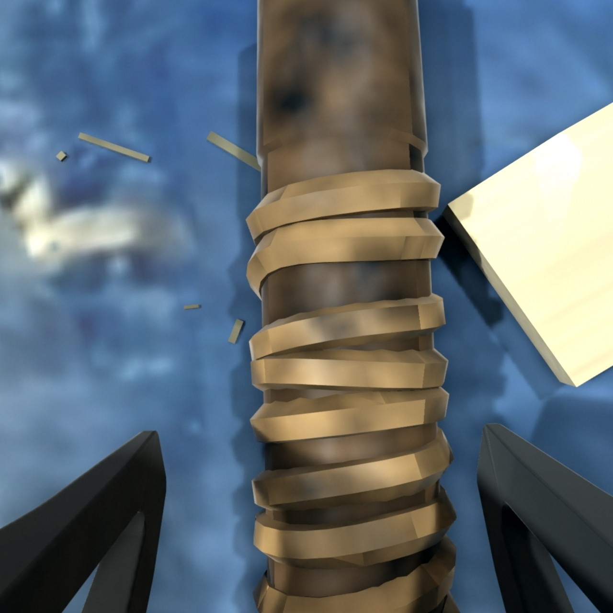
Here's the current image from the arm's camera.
camera to the point at (203, 576) distance pls Approx. 143 millimeters.
Does the point at (194, 386) lie beyond 300 millimeters of the camera? No.
How far away from the viewer does the point at (214, 368) sit? Approx. 147 millimeters.
Estimate how far the point at (203, 576) lies from the point at (194, 386) in the physical scene. Approx. 45 millimeters.
Estimate the distance between the camera and the point at (223, 176). Approx. 151 millimeters.
